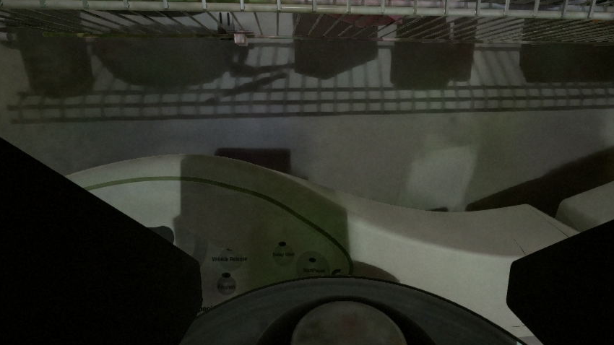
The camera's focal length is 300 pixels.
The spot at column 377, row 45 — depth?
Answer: 53.1 centimetres
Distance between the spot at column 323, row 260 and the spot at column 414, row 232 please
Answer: 9.9 centimetres
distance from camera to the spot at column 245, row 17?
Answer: 50.0 centimetres
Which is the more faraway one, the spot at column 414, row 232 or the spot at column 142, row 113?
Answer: The spot at column 142, row 113
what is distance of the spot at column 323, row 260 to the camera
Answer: 27.6 centimetres
